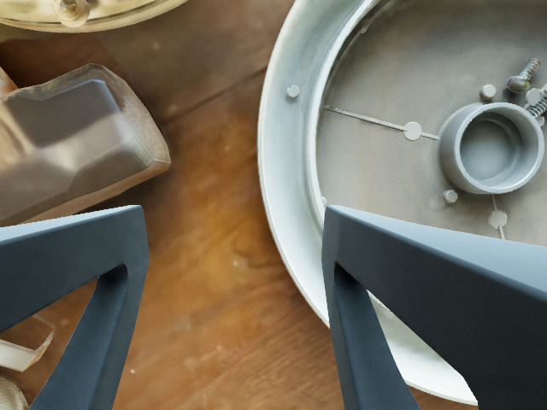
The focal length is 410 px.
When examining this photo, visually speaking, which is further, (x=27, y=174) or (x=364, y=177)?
(x=364, y=177)

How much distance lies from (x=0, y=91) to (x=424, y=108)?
0.168 m

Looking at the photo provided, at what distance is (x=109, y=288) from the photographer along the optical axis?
0.077 m

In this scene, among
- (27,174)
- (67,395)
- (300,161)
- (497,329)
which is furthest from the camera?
(300,161)

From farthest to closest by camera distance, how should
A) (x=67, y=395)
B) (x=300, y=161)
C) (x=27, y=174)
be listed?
(x=300, y=161) > (x=27, y=174) > (x=67, y=395)

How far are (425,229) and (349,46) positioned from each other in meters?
0.137

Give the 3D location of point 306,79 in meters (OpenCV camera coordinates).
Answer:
(0.013, -0.050, 0.162)

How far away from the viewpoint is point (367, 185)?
17.9cm

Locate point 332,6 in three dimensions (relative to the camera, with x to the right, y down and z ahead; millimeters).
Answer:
(23, -78, 160)

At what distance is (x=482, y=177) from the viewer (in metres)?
0.181

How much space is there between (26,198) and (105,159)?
2.9cm

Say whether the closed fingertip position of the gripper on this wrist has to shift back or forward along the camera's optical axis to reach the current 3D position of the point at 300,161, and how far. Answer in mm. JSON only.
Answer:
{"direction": "forward", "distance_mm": 73}

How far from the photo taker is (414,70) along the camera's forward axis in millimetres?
176

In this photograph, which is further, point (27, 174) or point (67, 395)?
point (27, 174)

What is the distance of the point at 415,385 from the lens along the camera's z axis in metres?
0.152

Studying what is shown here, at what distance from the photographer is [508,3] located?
0.573ft

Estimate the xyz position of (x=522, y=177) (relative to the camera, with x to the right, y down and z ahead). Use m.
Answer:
(0.102, -0.011, 0.170)

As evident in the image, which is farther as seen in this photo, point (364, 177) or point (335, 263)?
point (364, 177)

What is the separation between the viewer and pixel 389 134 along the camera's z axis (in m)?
0.178

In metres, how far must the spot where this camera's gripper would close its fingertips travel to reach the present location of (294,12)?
0.089

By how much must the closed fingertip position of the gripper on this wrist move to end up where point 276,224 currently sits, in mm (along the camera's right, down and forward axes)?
(10, 1, 65)

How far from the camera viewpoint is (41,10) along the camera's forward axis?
0.125 meters

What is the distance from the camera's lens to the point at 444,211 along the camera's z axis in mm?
181

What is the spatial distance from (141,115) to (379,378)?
0.418 feet

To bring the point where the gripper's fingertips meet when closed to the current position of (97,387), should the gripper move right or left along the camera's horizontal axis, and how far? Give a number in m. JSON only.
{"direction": "left", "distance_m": 0.020}

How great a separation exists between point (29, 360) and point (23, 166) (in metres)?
0.083

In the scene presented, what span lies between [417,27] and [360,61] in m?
0.028
